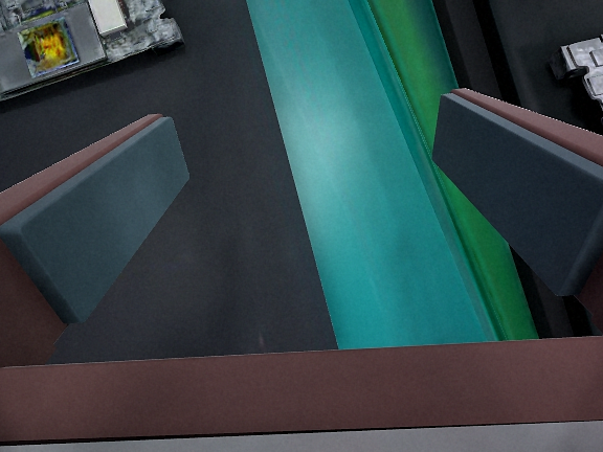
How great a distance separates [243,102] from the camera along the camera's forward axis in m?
0.172

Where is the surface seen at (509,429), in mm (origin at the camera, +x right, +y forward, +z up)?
(11, 17, -11)

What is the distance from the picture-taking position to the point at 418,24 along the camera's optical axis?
177mm

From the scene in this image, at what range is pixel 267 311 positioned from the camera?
0.159 m

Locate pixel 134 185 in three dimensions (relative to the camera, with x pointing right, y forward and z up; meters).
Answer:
(-0.037, 0.071, 0.009)

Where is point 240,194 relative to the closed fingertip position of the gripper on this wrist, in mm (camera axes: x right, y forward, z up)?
(-34, 60, -16)

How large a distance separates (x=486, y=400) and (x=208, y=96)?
185 millimetres

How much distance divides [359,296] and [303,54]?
0.489 ft

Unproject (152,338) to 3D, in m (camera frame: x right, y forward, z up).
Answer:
(-0.074, 0.158, -0.055)

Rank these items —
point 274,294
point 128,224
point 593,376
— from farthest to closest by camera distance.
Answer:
point 274,294
point 128,224
point 593,376

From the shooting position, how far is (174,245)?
0.163 metres

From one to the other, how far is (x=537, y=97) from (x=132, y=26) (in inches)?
8.07

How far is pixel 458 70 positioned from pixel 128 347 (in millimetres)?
221

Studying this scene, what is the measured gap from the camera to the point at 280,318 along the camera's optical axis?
15.8cm

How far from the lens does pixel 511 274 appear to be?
0.515 feet

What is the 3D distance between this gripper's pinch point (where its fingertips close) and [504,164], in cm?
6.3

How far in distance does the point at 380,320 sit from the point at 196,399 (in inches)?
6.51

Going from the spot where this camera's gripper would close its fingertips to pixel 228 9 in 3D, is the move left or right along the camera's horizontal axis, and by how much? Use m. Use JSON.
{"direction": "left", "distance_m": 0.042}

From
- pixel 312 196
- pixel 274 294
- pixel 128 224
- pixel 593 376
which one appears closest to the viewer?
pixel 593 376

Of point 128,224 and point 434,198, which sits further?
point 434,198

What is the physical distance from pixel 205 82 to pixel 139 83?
36 mm

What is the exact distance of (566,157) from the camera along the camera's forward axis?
0.047m

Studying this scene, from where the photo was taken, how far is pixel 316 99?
191 millimetres

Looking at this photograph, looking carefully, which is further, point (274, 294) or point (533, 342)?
point (274, 294)

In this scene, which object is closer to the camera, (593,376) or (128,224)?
(593,376)

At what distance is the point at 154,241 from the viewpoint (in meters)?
0.164

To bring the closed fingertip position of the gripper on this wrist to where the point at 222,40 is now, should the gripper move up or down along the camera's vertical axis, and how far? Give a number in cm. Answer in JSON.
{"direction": "up", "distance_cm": 7.0}
